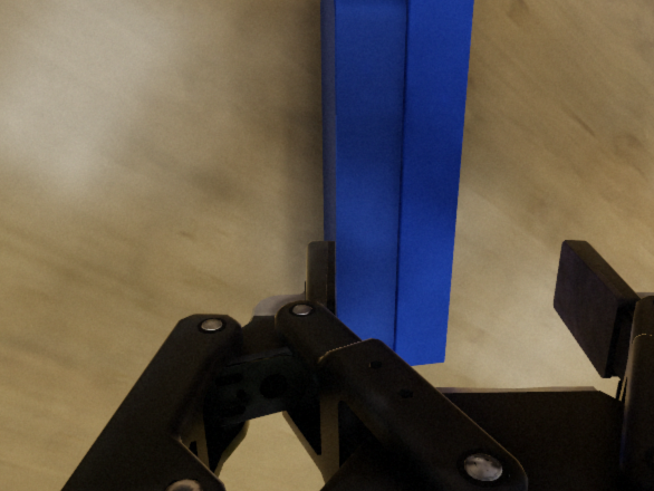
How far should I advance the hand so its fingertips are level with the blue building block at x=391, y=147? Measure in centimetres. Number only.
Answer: 2
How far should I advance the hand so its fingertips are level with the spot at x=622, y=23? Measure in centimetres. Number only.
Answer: 8
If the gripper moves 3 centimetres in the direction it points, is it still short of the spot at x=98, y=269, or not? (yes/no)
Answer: no
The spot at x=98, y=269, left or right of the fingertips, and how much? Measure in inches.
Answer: left by 4
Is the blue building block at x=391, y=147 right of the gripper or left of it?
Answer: left
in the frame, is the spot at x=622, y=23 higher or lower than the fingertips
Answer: higher
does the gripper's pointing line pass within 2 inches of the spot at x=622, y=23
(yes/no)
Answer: no
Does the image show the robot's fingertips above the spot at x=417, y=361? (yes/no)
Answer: yes
